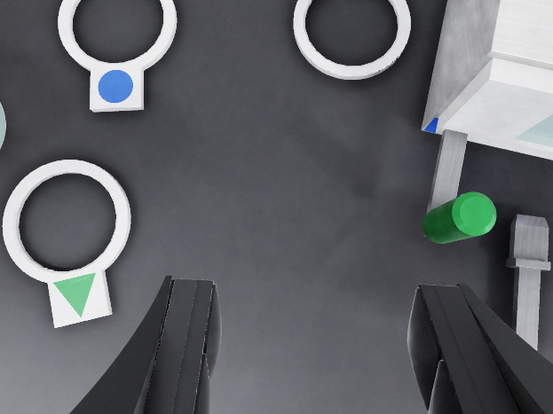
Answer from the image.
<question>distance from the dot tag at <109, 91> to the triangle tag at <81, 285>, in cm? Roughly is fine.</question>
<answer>10 centimeters</answer>
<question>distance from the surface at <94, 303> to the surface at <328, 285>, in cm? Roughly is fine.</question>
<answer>11 centimeters</answer>
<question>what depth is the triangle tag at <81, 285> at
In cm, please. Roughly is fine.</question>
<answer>25 centimeters</answer>
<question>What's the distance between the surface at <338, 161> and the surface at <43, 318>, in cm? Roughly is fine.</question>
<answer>16 centimeters</answer>
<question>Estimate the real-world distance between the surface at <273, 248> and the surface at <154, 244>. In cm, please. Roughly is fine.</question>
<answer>6 centimeters</answer>
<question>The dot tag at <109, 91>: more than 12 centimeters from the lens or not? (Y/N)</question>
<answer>Y</answer>
